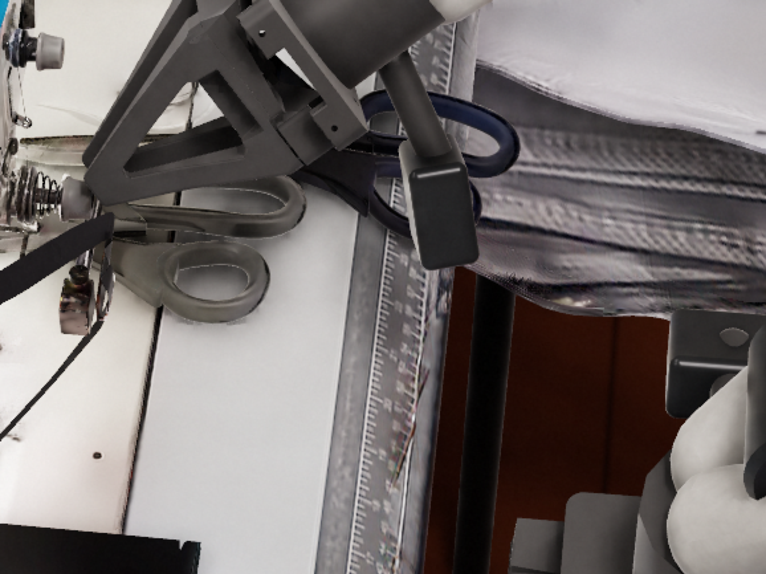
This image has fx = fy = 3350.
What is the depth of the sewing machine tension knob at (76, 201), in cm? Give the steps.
True span ≈ 1.5 cm
Opposite edges: (76, 179), (76, 218)
Apparent span = 218 - 179 = 39 px
Distance = focal length × true span / apparent span = 3350 × 1.5 / 39 = 128.8 cm
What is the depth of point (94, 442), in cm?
136.1
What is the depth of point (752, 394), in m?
0.98
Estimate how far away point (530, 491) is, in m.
2.27
